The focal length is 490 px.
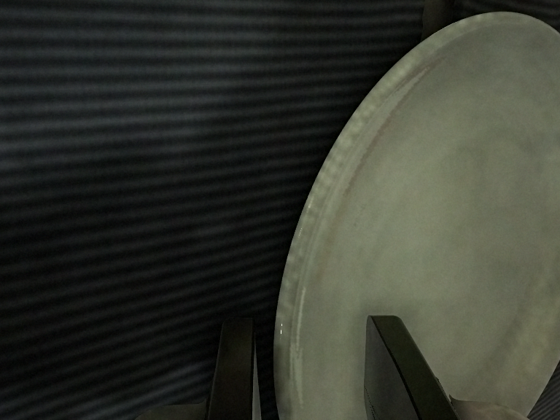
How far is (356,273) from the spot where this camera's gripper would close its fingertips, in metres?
0.023

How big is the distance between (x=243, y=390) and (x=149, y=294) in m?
0.027

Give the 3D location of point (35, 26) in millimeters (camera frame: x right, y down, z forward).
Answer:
(-36, -27, 71)

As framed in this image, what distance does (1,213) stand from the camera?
0.074 m

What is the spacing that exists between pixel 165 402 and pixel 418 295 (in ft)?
0.239

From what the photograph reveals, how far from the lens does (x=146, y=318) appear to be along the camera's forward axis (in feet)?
0.305

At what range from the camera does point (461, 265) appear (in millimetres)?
146

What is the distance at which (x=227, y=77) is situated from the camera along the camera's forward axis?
9.2 centimetres

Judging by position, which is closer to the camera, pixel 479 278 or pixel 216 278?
pixel 216 278

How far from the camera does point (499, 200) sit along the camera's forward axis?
0.150 meters

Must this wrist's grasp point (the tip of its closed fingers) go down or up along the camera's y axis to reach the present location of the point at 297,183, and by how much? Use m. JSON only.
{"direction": "up", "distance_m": 0.038}

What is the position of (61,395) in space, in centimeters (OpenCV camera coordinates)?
(-3.9, 3.3, 8.6)

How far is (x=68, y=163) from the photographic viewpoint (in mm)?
78

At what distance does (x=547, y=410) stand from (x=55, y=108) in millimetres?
238

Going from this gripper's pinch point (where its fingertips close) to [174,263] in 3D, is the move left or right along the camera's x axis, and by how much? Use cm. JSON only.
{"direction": "left", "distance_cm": 2.7}

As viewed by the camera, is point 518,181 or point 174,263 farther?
point 518,181

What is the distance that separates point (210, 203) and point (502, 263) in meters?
0.107

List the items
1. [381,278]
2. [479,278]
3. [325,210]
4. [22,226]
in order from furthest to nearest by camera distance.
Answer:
[479,278]
[381,278]
[325,210]
[22,226]

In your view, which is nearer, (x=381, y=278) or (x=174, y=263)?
(x=174, y=263)

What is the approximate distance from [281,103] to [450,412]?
0.063 m

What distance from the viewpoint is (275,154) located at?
4.03 inches

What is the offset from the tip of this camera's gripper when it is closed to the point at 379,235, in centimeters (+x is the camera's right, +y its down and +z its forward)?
(1.7, -2.6, 1.3)

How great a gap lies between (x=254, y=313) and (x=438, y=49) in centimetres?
6.9

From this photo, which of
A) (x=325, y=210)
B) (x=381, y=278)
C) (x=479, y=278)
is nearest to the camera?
(x=325, y=210)

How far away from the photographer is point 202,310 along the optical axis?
10.0 cm

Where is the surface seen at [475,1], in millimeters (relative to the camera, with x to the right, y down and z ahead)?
(49, -53, 126)

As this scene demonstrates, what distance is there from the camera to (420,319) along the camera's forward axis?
0.139 meters
